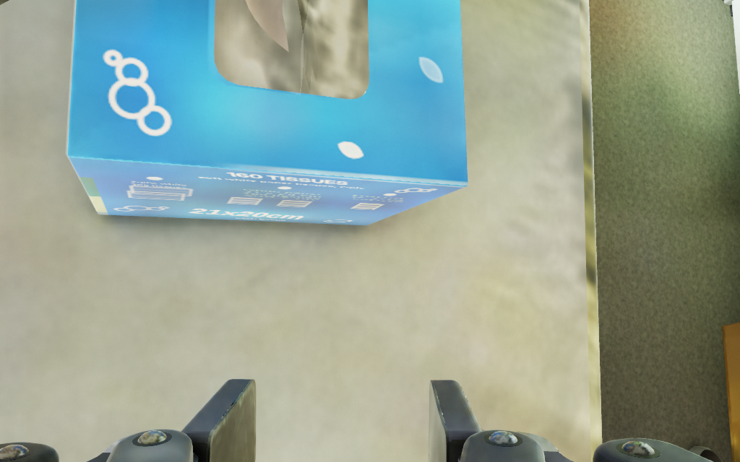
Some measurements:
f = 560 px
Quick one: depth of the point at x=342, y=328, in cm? It's about 25.9 centimetres away.
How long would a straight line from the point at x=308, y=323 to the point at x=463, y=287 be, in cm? The distance is about 8.3 centimetres.
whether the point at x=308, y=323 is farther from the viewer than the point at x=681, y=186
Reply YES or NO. NO
